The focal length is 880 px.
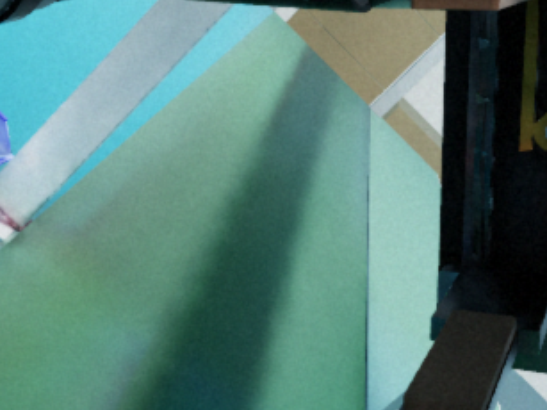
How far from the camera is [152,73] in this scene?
0.616m

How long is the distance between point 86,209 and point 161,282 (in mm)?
91

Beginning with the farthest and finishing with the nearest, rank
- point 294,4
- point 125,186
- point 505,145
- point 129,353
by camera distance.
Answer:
point 125,186, point 129,353, point 294,4, point 505,145

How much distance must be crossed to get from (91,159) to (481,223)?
2.140ft

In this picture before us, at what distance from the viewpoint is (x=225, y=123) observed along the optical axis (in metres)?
1.280

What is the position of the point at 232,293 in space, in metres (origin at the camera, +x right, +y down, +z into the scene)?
(-0.040, 0.087, 0.879)

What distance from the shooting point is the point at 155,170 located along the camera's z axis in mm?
960

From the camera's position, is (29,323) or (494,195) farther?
(29,323)

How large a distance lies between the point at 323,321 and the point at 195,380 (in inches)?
12.67

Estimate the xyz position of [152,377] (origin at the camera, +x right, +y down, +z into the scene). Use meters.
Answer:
(-0.090, 0.128, 0.666)

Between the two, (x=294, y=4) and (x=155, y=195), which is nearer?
(x=294, y=4)

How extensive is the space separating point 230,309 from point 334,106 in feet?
4.092

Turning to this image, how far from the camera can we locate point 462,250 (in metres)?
0.254

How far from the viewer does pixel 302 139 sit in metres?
1.562

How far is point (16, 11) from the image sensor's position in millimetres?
507

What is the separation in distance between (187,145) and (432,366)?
929 mm

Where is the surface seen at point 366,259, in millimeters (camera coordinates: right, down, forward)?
(139, 81, 1321)

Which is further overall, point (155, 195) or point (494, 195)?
point (155, 195)

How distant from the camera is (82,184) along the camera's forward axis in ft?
2.650

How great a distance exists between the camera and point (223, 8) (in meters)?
0.597

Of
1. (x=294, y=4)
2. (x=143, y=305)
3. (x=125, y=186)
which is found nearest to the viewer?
(x=294, y=4)

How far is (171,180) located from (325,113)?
96.7 cm

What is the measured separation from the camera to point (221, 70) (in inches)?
58.62
